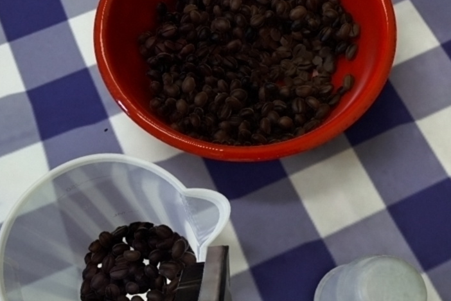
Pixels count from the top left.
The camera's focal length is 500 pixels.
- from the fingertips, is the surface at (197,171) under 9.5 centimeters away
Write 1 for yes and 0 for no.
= 0
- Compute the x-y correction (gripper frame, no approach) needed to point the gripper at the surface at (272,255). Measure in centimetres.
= left: 1.8, then down: 5.1
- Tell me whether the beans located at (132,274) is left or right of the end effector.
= left
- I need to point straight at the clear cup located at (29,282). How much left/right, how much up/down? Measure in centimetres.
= left: 12.7, then down: 3.4
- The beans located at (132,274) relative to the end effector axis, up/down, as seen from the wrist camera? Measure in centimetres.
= down: 5.4
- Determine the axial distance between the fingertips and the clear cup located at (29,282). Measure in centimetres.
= 3.9
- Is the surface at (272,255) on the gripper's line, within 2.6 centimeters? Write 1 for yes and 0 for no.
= 0
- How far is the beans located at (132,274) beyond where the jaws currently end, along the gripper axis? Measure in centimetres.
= 8.3
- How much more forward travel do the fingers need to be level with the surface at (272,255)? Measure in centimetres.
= 10.2
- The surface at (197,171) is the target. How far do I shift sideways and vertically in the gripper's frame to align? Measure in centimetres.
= left: 6.2, then down: 1.2
